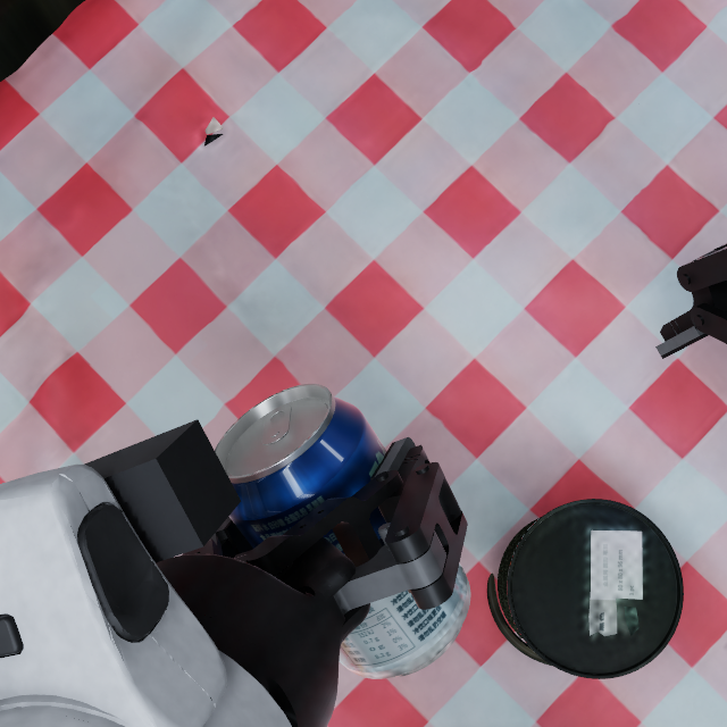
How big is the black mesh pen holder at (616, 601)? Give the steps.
Actual size ≈ 8.7 cm
Opposite edges: (511, 540), (672, 637)
Size in pixels = √((672 - 511)² + (637 - 540)²) = 188 px
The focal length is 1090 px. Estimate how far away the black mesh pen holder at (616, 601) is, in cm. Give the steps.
Depth = focal length · actual size / size in pixels = 1090 · 8.7 / 188 = 50.4 cm
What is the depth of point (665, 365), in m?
0.619
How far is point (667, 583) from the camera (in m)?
0.513
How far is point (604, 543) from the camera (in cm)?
51.6
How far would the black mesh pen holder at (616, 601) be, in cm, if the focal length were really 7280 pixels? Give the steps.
Depth = focal length · actual size / size in pixels = 7280 · 8.7 / 188 = 336.9 cm
